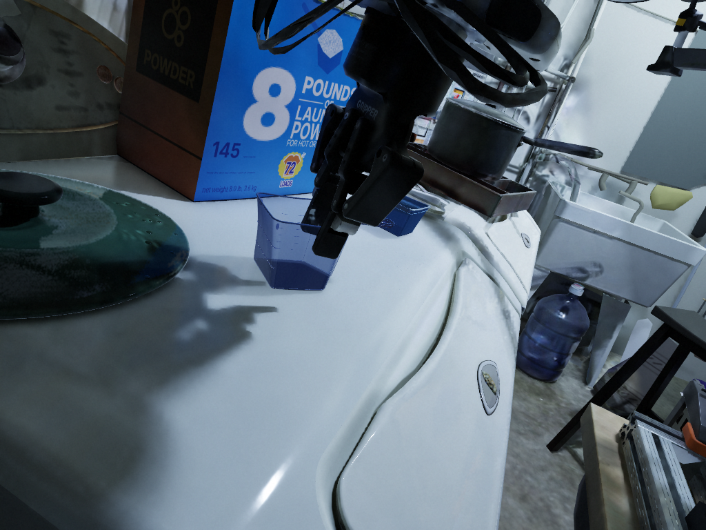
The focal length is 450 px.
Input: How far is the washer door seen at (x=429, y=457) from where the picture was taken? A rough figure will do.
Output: approximately 31 cm
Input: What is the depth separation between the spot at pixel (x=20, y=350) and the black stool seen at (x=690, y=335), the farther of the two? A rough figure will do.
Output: approximately 125 cm
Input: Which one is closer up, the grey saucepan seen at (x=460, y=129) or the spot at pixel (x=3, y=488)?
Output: the spot at pixel (x=3, y=488)
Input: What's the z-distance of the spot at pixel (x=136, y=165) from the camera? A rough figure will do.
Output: approximately 55 cm
